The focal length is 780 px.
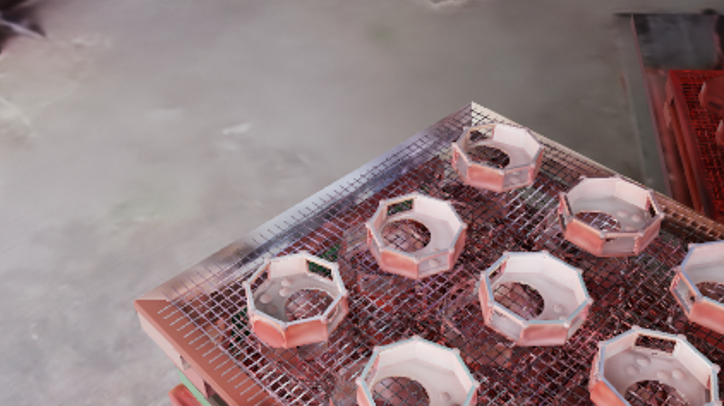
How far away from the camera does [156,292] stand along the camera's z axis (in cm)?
97.1

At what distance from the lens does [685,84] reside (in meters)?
2.237

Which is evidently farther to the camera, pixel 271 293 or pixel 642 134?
pixel 642 134

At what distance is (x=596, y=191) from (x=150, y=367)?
118.6 cm

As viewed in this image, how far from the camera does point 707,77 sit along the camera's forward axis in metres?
2.213

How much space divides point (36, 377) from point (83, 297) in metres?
0.262

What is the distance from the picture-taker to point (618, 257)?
41.19 inches

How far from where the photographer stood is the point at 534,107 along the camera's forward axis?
2567 mm

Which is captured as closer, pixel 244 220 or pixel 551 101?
pixel 244 220

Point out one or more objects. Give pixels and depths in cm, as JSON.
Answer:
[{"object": "open octagonal shell", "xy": [632, 204], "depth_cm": 107.2}, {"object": "dark red tray", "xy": [687, 88], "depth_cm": 222.5}]

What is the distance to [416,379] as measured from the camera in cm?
85.9

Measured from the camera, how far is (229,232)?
2.180m

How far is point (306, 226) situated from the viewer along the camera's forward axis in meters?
1.079

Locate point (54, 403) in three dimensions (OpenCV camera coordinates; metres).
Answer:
(-0.716, 0.468, 1.763)

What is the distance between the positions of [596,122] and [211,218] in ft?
3.998

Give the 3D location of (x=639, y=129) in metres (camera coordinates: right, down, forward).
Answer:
(0.836, -0.223, 2.454)

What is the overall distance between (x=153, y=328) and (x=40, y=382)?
3.384 feet

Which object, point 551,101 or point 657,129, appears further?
point 551,101
